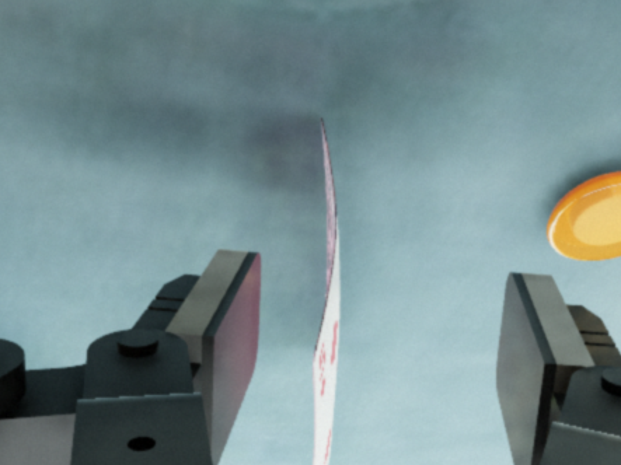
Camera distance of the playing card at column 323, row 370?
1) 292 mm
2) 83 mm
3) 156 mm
3
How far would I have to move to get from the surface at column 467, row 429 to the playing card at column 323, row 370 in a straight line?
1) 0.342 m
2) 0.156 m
2
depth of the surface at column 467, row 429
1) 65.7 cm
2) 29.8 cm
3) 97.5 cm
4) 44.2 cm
2
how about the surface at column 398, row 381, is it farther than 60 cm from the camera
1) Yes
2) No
2
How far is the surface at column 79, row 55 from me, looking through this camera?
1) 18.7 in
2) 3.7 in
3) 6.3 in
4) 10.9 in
3
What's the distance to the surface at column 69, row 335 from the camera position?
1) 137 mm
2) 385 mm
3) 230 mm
3
